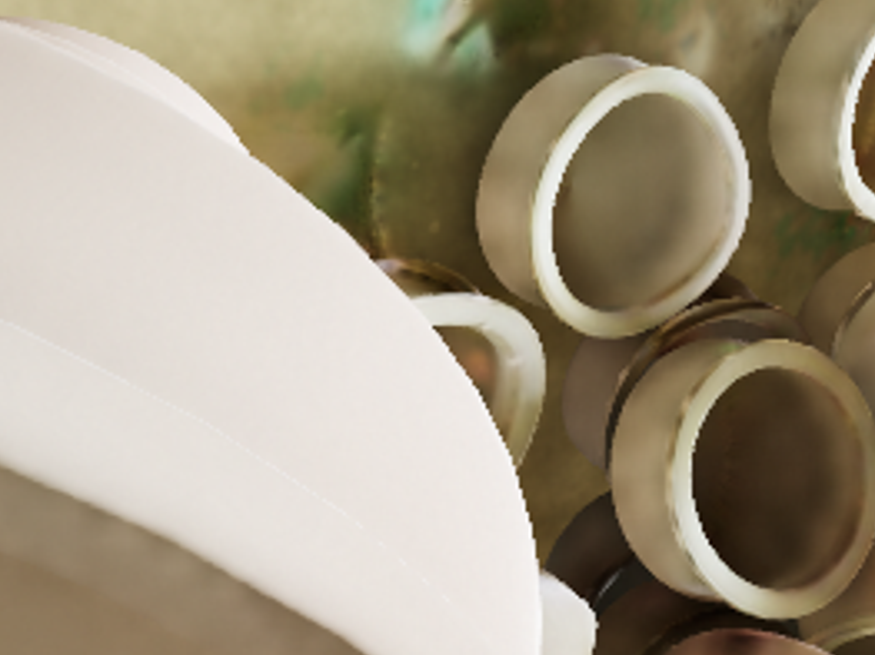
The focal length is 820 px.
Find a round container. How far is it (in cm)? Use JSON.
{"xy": [600, 251], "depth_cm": 44.9}
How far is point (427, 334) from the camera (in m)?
0.080
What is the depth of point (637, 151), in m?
0.437
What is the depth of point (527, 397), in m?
0.397
